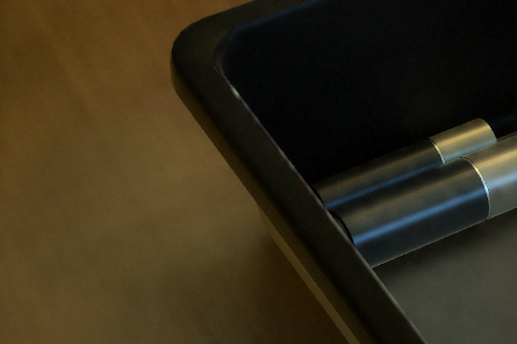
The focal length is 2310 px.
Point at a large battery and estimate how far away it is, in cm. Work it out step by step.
Pixel: (494, 166)
Endpoints: (432, 168), (458, 231)
Size in the image = sqrt((458 - 432)^2 + (231 - 168)^2) = 68 px
True size ≈ 1.4 cm
Depth = focal length * true size / size in the image = 2310 * 1.4 / 68 = 47.6 cm
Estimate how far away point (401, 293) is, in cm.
46.8
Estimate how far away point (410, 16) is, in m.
0.474
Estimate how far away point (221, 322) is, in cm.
46.5
